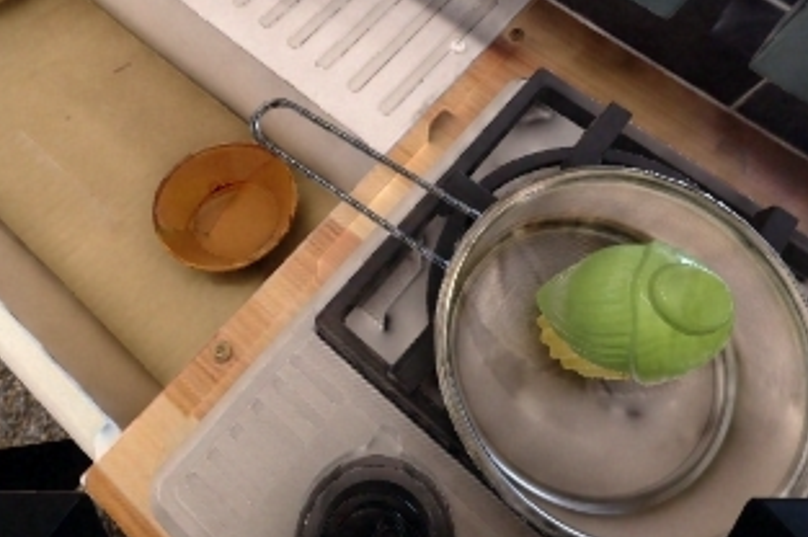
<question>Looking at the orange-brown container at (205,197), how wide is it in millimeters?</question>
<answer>Approx. 80 mm</answer>
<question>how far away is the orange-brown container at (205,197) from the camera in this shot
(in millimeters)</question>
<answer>Approx. 294 mm</answer>
